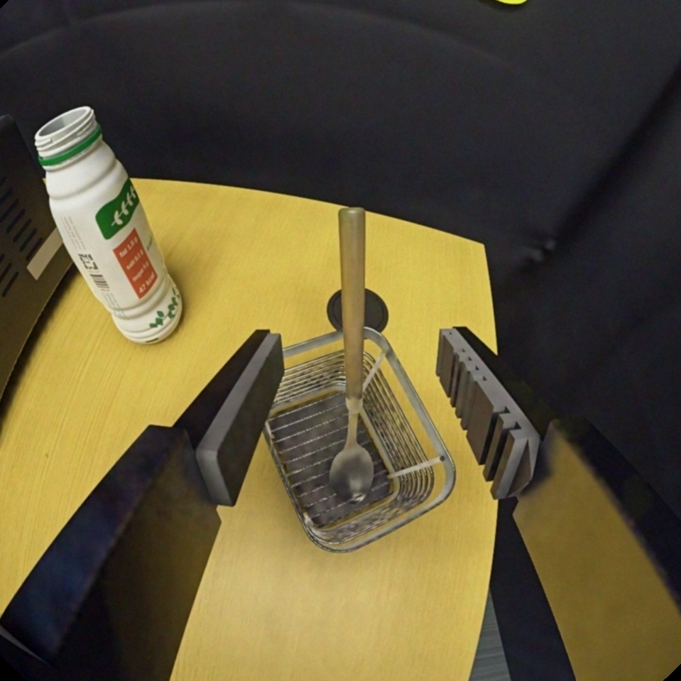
> How far is the wooden-handled spoon at (358, 476) from me, looking through this camera? (Unit: millimetres) Answer in JSON.
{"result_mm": 215}
> How far is the silver wire basket at (315, 444) from me, looking through this camera? (Unit: millimetres) Answer in JSON.
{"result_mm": 229}
> How far is the white drink bottle at (114, 236) from me, looking through this camera? (Unit: millimetres) Answer in JSON.
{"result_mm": 154}
> How far is the spot at (561, 290) from me, looking through this camera? (Unit: millimetres) Answer in JSON.
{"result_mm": 652}
> How far is the spot at (425, 41) from me, looking through this camera? (Unit: millimetres) Answer in JSON.
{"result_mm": 283}
> How far is the spot at (290, 58) from me, looking through this camera? (Unit: millimetres) Answer in JSON.
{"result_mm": 320}
